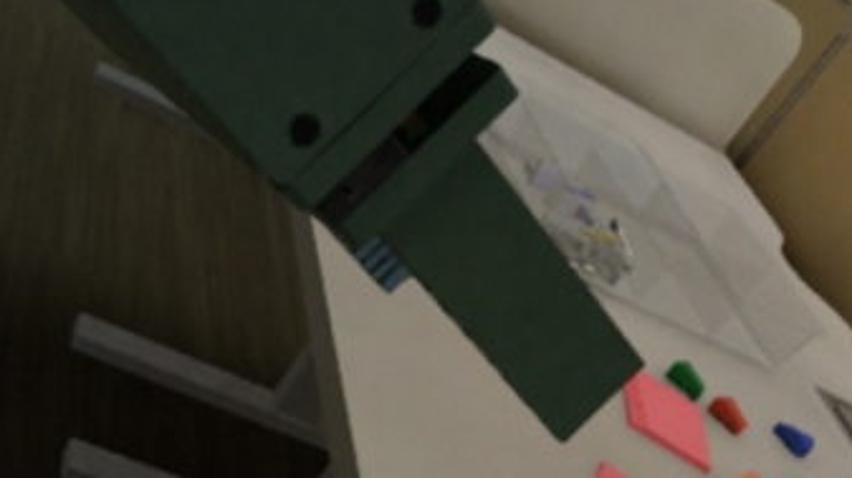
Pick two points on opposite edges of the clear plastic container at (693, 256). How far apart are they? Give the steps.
Actual size ≈ 35.3 cm
Opposite edges: (508, 163), (826, 331)
Size in the image = √((826 - 508)² + (331 - 163)²) = 360 px
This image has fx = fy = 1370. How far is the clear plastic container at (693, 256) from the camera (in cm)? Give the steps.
Distance from the camera = focal length · actual size / size in the image = 1370 · 35.3 / 360 = 134.3 cm
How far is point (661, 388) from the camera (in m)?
1.136
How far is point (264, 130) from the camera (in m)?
0.204
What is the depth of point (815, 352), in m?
1.487
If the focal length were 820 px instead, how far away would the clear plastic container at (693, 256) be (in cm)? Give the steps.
Distance from the camera = focal length · actual size / size in the image = 820 · 35.3 / 360 = 80.4 cm
